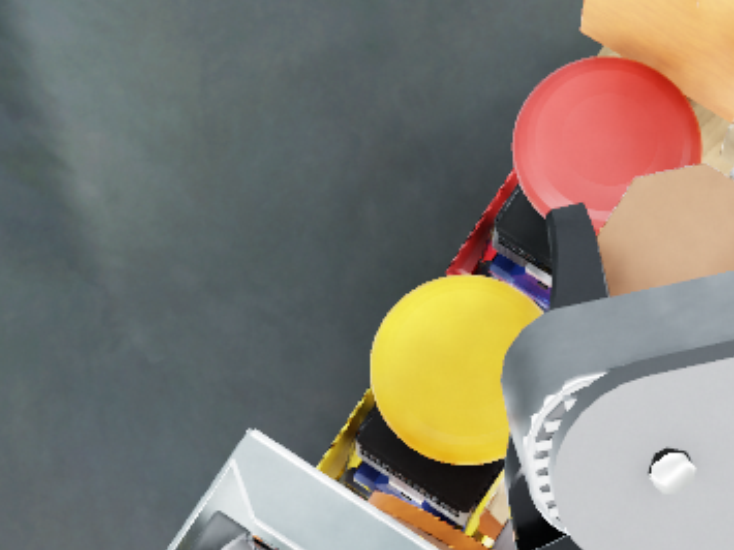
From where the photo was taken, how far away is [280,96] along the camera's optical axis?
0.817 m

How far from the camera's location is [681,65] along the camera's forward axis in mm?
666

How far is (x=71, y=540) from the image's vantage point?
31.10 inches

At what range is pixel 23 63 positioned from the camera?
2.693 feet

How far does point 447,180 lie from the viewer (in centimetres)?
81.0

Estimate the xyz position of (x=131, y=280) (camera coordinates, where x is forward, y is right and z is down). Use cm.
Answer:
(80.6, -6.0, 0.1)

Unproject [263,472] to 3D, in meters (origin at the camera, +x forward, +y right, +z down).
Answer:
(0.556, -0.018, 0.035)

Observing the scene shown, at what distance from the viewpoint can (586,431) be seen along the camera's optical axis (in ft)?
1.319

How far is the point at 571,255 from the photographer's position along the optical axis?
534mm

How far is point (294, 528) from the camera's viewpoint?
553 mm

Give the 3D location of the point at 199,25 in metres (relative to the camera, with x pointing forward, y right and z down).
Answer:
(0.822, -0.044, -0.065)

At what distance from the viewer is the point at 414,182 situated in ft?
2.657
